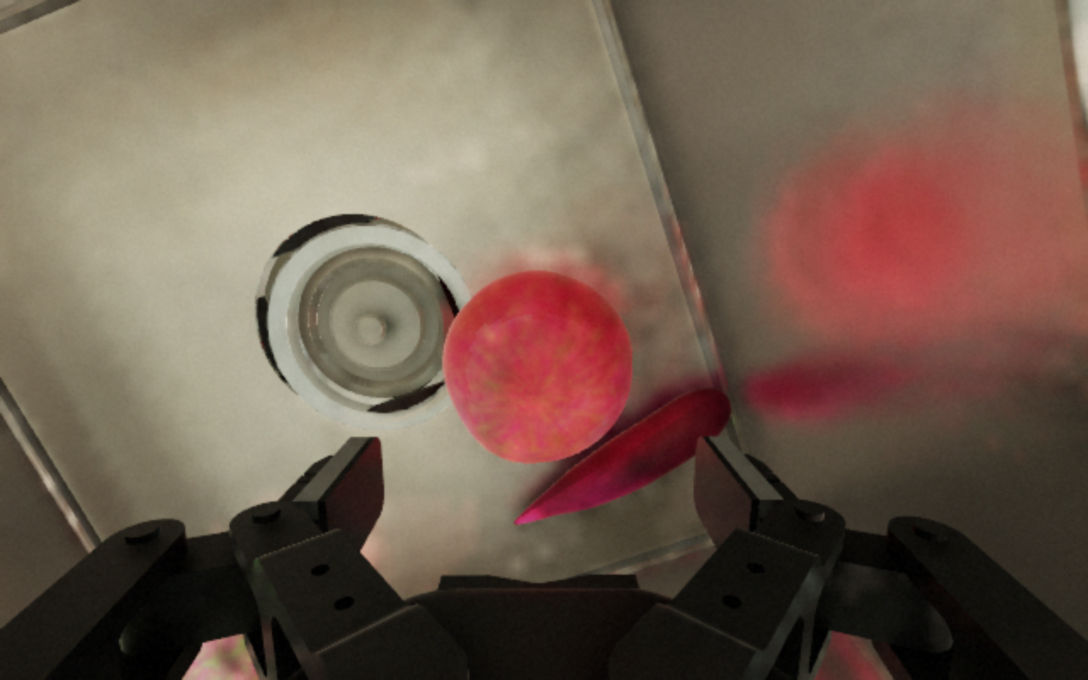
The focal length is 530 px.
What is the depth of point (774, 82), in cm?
13.4
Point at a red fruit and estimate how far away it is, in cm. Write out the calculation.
Location: (504, 356)
Edge pixels: (496, 279), (581, 450)
Size in the image = sqrt((581 - 496)^2 + (450 - 279)^2) = 191 px
Actual size ≈ 8.1 cm
Depth = focal length * actual size / size in the image = 530 * 8.1 / 191 = 22.5 cm
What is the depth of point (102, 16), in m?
0.244
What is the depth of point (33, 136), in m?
0.255
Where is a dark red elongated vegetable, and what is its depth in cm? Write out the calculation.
Location: (641, 458)
Edge pixels: (540, 520), (729, 398)
Size in the image = sqrt((729 - 540)^2 + (520 - 398)^2) = 225 px
Actual size ≈ 11.5 cm
Depth = focal length * actual size / size in the image = 530 * 11.5 / 225 = 27.1 cm
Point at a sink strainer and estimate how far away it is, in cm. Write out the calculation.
Location: (368, 335)
Edge pixels: (355, 394), (391, 250)
Size in the image = sqrt((391 - 355)^2 + (394 - 250)^2) = 148 px
Actual size ≈ 8.1 cm
Depth = focal length * actual size / size in the image = 530 * 8.1 / 148 = 29.0 cm
